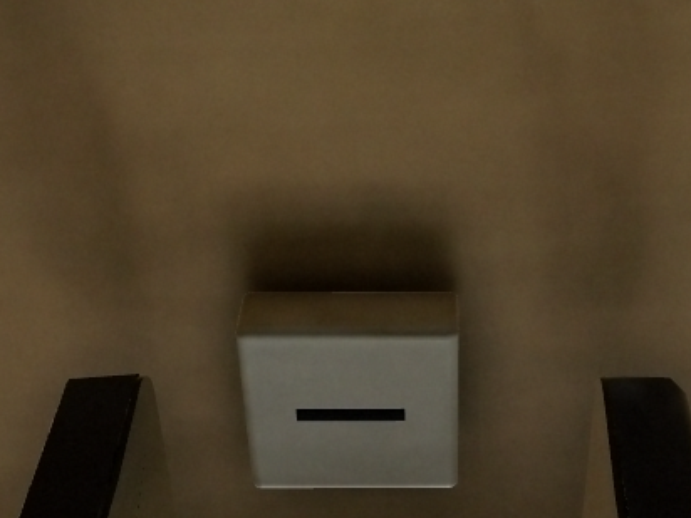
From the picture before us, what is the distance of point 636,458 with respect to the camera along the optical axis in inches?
3.73

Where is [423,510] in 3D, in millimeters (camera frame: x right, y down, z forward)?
(8, 25, 130)

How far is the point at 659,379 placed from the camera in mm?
102

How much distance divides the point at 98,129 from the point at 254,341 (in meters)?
0.022

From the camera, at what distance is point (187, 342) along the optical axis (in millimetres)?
119

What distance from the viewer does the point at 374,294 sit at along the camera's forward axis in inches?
4.44

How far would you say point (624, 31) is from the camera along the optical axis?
9.8cm

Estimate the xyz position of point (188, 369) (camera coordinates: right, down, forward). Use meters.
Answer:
(-0.014, 0.010, 0.121)

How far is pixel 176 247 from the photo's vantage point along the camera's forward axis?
0.113 m

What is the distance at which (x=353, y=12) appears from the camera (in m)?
0.099

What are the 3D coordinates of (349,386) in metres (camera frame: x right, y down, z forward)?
(0.000, 0.011, 0.112)

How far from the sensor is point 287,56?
101 mm

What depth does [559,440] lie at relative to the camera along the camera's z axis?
0.406ft
